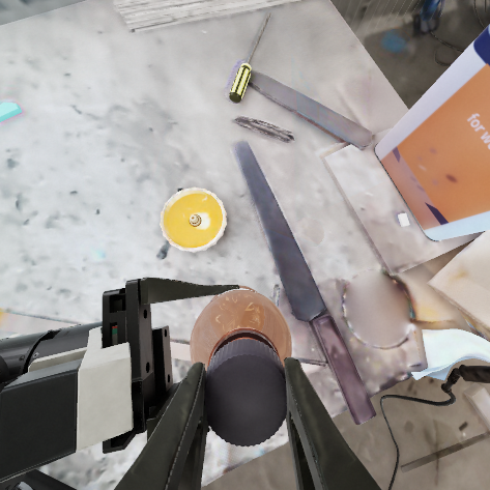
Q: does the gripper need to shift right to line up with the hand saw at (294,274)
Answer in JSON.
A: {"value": true}
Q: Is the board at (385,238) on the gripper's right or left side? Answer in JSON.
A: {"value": "right"}
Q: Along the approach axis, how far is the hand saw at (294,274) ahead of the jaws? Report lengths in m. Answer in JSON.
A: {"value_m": 0.240}
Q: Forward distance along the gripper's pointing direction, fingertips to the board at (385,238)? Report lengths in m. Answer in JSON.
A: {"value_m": 0.267}
